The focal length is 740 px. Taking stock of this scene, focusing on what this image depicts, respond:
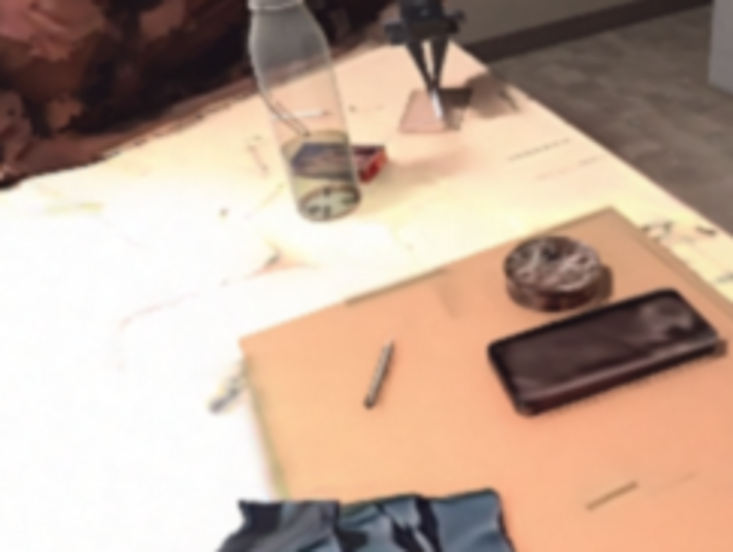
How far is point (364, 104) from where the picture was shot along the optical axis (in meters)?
1.063

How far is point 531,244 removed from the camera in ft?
2.124

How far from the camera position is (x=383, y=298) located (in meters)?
0.673

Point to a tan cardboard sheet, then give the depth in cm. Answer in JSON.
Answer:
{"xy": [731, 508], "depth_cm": 42.3}

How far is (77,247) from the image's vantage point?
34.24 inches

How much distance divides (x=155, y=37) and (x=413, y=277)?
24.20 inches

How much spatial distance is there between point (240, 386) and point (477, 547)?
0.256 metres

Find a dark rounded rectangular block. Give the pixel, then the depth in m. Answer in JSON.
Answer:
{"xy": [573, 374], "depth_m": 0.523}

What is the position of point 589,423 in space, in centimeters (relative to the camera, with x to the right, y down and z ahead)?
(15.9, 10.4, 50.3)

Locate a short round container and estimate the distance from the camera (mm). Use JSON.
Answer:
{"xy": [552, 268], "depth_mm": 609}

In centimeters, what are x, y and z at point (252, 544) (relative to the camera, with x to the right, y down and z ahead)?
(-6.5, 16.3, 46.6)

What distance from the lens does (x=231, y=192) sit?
911 millimetres

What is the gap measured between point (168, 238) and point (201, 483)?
0.370 m

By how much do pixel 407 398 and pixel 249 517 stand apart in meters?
0.138

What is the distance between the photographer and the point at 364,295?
68.3cm

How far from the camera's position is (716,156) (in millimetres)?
2509

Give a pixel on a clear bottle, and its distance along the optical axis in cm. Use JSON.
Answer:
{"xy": [310, 168], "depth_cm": 76.9}

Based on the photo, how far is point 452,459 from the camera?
0.505m
